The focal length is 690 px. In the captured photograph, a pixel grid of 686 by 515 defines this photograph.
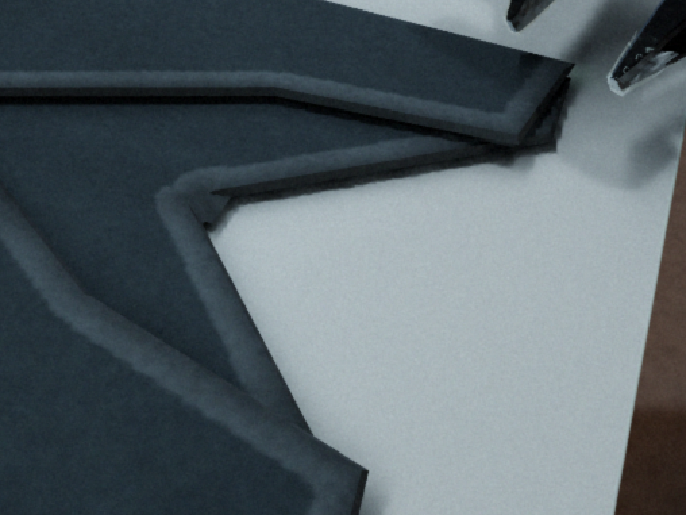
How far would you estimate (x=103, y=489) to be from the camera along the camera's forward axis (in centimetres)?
11.6

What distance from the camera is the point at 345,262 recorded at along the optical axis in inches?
6.26

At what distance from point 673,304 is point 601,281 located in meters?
1.028

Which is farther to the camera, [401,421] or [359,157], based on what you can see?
[359,157]

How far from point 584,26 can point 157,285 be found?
15.9 cm

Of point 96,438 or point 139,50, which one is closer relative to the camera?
point 96,438

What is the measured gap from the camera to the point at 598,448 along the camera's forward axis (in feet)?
0.442

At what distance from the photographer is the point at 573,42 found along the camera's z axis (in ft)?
0.707

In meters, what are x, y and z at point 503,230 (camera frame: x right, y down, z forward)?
(0.038, -0.007, 0.167)

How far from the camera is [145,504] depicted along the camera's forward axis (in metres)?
0.115

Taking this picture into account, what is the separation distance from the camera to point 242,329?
0.462 feet

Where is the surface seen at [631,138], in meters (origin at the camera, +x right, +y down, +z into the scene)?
(0.078, -0.032, 0.189)

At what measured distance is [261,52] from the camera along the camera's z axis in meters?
0.191

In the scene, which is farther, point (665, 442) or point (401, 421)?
point (665, 442)

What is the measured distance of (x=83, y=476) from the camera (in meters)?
0.117

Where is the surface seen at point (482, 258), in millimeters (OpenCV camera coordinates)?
(32, 0, 162)

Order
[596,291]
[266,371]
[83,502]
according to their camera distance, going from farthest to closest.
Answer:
[596,291], [266,371], [83,502]

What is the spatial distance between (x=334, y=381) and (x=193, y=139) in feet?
0.243

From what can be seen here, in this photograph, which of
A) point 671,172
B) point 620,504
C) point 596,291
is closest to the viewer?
point 596,291

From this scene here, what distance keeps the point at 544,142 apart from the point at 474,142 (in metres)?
0.019

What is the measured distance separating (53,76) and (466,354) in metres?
0.128

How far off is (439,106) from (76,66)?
3.84 inches

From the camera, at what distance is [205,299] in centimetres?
14.5
